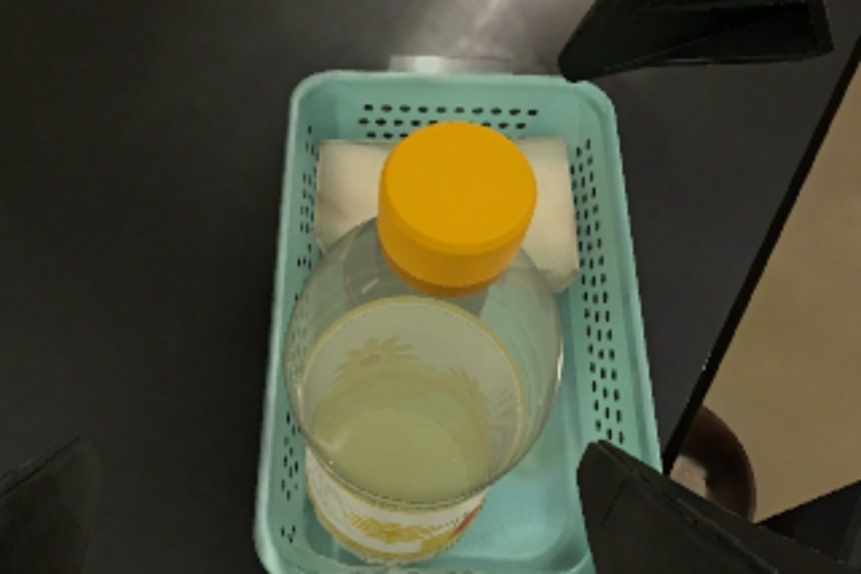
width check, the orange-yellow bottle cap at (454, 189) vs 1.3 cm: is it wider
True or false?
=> True.
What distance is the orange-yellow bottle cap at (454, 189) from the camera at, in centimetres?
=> Roughly 16.2 cm from the viewpoint.
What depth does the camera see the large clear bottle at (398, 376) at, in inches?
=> It's 7.8 in away.
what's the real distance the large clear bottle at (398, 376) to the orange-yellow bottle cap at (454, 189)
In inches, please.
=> 2.2 in
